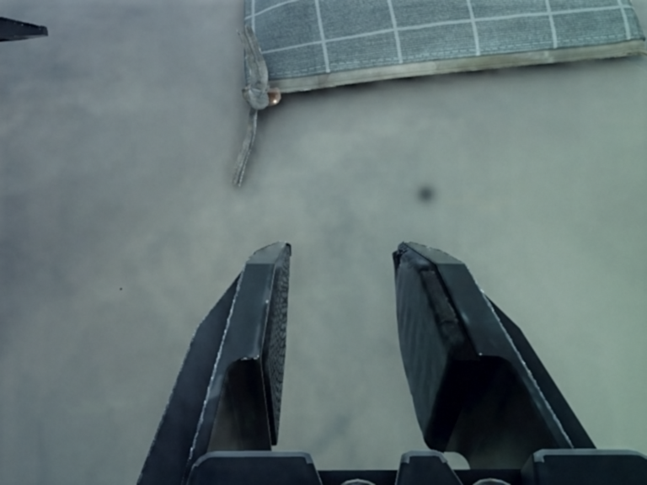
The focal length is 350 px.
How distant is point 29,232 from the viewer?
0.565ft

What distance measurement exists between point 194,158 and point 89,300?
8.3 cm

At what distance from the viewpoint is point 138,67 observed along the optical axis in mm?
210

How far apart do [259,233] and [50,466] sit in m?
0.120

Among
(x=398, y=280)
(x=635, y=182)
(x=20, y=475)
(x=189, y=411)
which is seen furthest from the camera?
(x=635, y=182)

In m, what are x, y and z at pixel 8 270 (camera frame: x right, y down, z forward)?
(-0.147, 0.013, 0.165)

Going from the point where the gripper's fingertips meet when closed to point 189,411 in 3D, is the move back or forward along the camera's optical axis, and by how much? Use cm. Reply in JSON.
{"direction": "back", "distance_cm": 5.4}

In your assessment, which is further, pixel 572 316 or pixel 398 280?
pixel 572 316

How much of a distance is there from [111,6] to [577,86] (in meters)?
0.289

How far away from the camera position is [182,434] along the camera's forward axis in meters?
0.050

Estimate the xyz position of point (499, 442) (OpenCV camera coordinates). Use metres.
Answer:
(0.028, 0.032, 0.057)

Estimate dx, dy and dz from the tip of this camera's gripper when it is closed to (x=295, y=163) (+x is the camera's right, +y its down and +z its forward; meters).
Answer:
(-0.020, -0.044, 0.074)

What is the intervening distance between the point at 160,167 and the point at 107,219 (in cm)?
3.6

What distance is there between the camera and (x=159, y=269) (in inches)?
6.38

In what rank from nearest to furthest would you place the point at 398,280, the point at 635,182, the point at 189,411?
the point at 189,411 → the point at 398,280 → the point at 635,182

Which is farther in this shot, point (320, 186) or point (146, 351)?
point (320, 186)

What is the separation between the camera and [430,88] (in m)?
0.195

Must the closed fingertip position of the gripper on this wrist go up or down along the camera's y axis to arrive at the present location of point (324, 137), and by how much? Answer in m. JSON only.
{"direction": "up", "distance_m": 0.059}

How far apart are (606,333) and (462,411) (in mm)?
121

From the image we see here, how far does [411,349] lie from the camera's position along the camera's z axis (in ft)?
0.259

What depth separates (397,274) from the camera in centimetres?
9.6

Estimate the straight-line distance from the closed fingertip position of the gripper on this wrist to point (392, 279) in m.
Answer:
0.057

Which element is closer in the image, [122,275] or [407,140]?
[122,275]

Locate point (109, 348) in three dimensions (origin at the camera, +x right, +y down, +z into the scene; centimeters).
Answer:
(-9.1, 4.5, 15.0)

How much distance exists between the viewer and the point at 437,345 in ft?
0.206

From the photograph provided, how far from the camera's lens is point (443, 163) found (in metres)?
0.177
